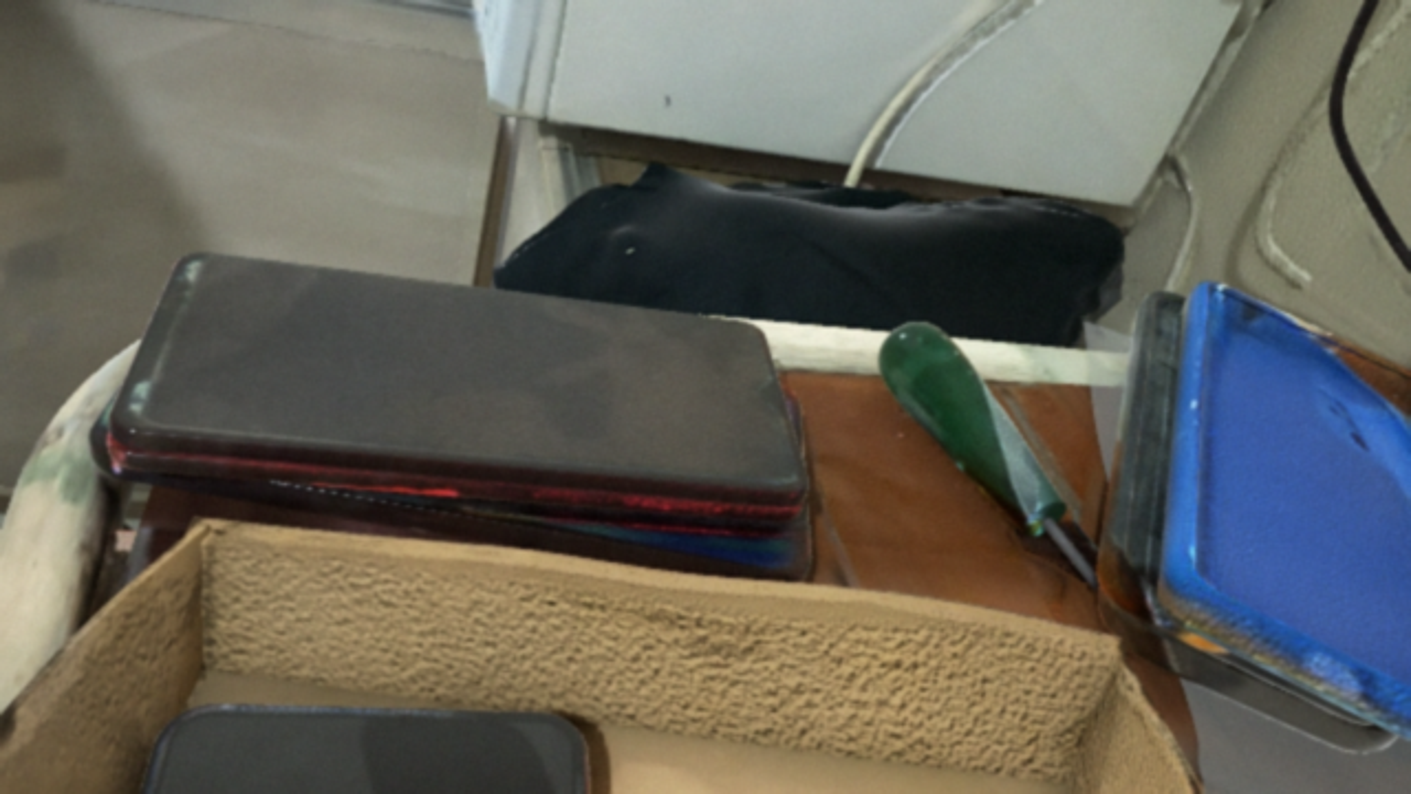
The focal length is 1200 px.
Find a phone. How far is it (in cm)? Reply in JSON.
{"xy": [232, 376], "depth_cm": 26.6}
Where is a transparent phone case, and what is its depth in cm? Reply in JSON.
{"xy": [1218, 678], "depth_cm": 28.5}
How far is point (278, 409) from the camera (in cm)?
26.1
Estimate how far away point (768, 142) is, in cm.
74.9
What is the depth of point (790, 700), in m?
0.242
